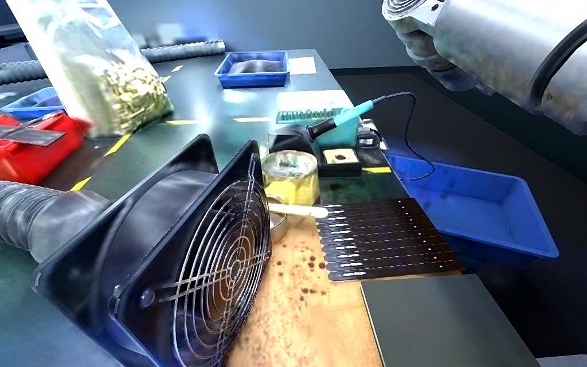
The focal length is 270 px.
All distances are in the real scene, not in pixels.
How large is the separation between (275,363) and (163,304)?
0.144 metres

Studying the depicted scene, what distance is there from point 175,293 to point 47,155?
50.9 centimetres

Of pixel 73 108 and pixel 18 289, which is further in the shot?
pixel 73 108

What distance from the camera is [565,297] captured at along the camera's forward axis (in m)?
1.059

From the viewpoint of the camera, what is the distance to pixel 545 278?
3.694 feet

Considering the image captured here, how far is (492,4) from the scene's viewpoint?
157mm

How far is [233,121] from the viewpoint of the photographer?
2.243 feet

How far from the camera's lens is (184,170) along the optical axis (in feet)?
0.735

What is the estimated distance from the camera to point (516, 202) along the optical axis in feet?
2.501

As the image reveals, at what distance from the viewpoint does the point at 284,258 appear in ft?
1.092

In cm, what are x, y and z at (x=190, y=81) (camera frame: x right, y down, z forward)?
(-38.0, -37.6, 98.0)

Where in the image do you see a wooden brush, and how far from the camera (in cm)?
[321, 213], 34.3 cm

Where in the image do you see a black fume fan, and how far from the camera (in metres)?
(184, 248), 0.159 metres

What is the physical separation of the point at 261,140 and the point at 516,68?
49.0 centimetres

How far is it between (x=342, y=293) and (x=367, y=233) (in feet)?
0.320

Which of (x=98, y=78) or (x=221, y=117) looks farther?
(x=221, y=117)

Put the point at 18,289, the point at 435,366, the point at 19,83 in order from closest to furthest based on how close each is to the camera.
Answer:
1. the point at 435,366
2. the point at 18,289
3. the point at 19,83

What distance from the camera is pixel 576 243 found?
50.17 inches

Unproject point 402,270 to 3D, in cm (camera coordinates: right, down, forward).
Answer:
(12.8, 10.2, 31.3)
